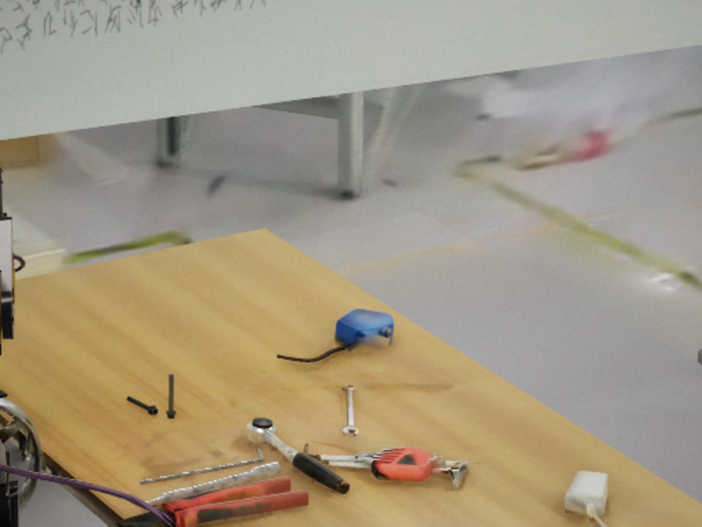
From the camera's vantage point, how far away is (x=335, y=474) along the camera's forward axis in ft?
10.13

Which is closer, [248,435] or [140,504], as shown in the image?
[140,504]

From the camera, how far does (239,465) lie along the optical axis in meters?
3.14

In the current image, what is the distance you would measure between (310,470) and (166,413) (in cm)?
23.4

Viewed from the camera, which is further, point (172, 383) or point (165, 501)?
point (172, 383)

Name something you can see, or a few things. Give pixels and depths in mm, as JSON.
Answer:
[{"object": "blue faceted block", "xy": [364, 323], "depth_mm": 3448}, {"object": "silver combination wrench", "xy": [350, 419], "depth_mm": 3250}, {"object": "black handled ratchet", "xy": [266, 430], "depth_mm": 3190}, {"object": "chrome handwheel", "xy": [6, 408], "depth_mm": 3082}, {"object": "white charger", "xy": [580, 490], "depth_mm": 3042}]

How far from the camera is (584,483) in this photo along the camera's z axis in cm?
305.6

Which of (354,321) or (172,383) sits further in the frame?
(354,321)

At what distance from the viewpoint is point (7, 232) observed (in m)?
2.64

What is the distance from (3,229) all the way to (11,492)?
0.30m

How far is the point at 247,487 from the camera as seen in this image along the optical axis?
3.06 m

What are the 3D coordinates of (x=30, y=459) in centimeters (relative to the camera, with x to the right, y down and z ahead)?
(-36.6, 22.3, 312.9)

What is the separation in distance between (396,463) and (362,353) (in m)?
0.35

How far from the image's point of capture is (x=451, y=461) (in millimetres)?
3141

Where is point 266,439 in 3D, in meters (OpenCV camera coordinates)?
(-0.098, 0.205, 3.183)

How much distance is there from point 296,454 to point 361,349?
0.33m

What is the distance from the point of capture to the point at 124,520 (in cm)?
298.3

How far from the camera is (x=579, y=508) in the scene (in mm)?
3038
